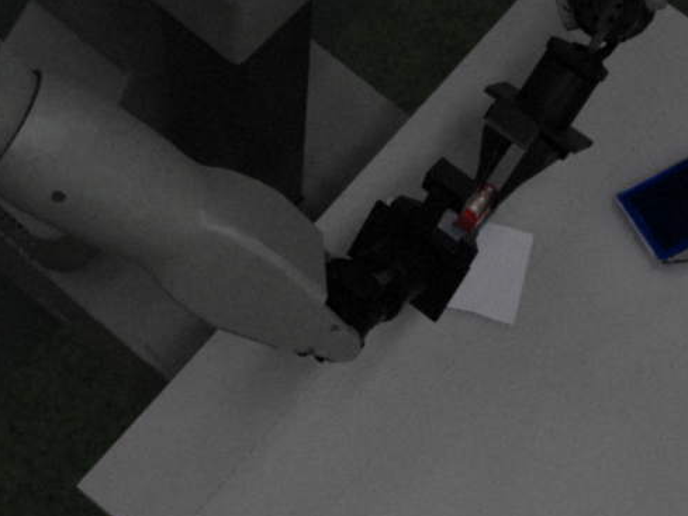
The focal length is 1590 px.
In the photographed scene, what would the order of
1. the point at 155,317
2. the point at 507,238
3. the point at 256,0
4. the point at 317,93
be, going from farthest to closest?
1. the point at 317,93
2. the point at 155,317
3. the point at 507,238
4. the point at 256,0

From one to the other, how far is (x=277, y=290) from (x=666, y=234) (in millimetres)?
523

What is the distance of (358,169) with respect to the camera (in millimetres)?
2143

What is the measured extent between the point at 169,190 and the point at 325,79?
1.033 metres

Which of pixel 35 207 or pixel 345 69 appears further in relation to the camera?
pixel 345 69

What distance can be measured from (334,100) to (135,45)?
0.366 metres

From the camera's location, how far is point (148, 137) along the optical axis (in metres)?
1.191

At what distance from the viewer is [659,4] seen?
1.410 m

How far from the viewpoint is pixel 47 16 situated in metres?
1.952

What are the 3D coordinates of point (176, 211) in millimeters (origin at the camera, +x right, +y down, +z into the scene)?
(-126, -35, 1191)

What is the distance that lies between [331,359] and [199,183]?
0.185 m

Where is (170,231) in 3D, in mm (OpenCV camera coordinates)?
(-130, -20, 1194)

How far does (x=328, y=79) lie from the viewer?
7.202 feet

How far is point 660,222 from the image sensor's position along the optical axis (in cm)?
159.8

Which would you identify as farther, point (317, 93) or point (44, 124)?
point (317, 93)

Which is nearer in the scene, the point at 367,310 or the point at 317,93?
the point at 367,310

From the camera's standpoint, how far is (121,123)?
117.6cm

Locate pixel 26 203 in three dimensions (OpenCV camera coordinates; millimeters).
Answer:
(-233, -40, 1165)

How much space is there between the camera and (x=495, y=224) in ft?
5.262

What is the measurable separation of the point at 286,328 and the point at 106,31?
729 mm

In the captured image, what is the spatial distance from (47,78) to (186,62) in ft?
1.833

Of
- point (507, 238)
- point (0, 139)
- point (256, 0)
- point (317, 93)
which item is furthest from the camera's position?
point (317, 93)

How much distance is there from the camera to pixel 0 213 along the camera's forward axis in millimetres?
2006
